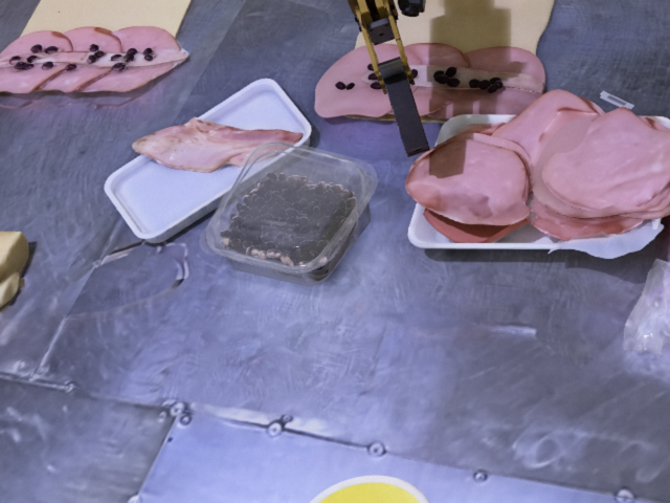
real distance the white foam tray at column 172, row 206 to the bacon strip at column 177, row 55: 0.24 meters.
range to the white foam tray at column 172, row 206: 1.46 meters.
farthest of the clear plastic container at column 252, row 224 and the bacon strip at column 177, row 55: The bacon strip.
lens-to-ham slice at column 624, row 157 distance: 1.28 meters.
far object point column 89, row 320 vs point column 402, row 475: Point column 89, row 320.
